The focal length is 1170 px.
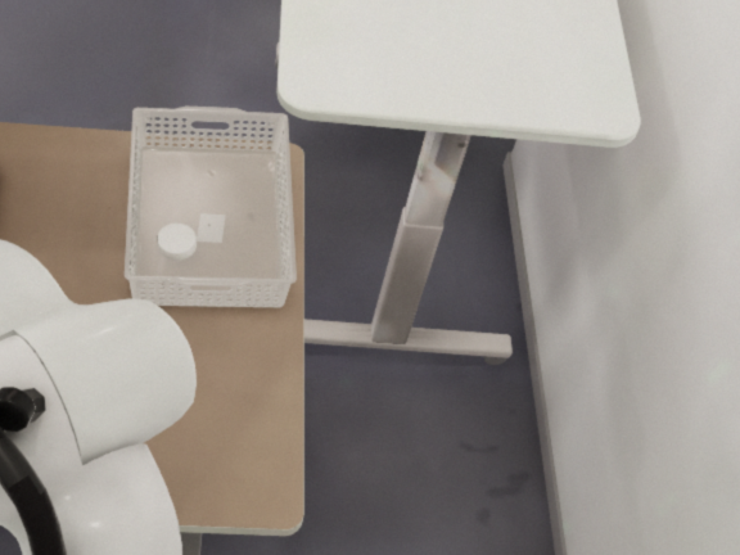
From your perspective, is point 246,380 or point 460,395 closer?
point 246,380

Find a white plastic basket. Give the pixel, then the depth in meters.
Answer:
[233, 246], 1.565 meters

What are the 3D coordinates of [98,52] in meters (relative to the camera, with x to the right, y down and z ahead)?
(-0.698, -0.579, 2.990)

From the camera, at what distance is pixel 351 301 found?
8.696 ft

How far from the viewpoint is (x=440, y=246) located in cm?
278.3

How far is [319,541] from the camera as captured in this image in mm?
2301

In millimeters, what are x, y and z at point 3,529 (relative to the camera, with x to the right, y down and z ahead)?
(-700, 482, 2216)

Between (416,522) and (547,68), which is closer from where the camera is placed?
(547,68)

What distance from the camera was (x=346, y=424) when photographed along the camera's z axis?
8.082 feet

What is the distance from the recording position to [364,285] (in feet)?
8.797

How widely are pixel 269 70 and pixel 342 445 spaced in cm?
109.5

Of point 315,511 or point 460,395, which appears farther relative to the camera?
point 460,395

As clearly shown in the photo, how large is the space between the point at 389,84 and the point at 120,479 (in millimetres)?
1088

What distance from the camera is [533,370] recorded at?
258.5cm

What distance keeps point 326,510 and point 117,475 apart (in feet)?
5.154

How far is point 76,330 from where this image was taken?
812 millimetres

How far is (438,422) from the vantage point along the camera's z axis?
2501 millimetres

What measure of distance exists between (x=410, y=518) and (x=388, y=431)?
19.9cm
